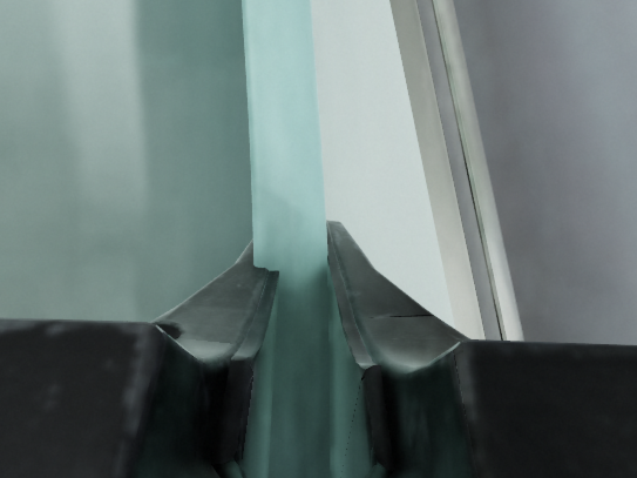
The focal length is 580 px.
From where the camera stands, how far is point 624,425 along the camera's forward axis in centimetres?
3.3

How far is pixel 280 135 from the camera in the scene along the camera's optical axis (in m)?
0.107

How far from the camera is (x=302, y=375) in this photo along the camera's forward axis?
111 mm

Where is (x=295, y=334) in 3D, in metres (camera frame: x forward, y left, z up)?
(0.109, 0.005, -0.018)

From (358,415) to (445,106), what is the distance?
20.1 centimetres

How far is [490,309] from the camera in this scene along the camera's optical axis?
0.244m

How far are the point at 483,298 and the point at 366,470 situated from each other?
192 millimetres

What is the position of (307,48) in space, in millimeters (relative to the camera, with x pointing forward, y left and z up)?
(115, 3, 38)

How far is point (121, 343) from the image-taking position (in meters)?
0.034

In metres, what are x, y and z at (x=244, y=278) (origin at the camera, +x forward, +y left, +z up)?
(0.101, 0.013, -0.007)

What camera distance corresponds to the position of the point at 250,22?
108mm

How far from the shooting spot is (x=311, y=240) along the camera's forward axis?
0.362ft

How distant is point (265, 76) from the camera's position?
107 millimetres

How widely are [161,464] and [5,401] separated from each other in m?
0.010

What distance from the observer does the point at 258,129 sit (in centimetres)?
10.6

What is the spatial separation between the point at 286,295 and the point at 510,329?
0.161 meters
